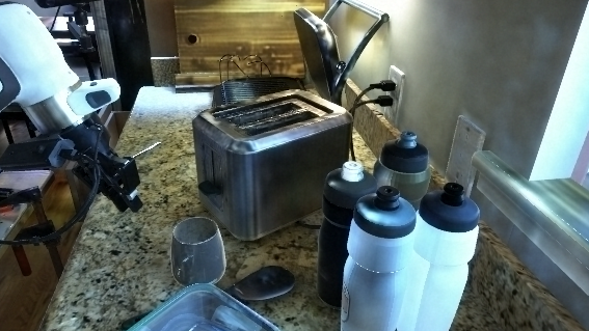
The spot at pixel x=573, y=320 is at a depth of 49.8 cm.
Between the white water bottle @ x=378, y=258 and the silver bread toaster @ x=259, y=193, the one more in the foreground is the white water bottle.
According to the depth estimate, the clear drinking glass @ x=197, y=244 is 60.7 cm from the camera.
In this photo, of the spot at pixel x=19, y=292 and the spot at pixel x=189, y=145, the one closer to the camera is the spot at pixel x=189, y=145.
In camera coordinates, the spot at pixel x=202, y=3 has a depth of 134.4 cm.
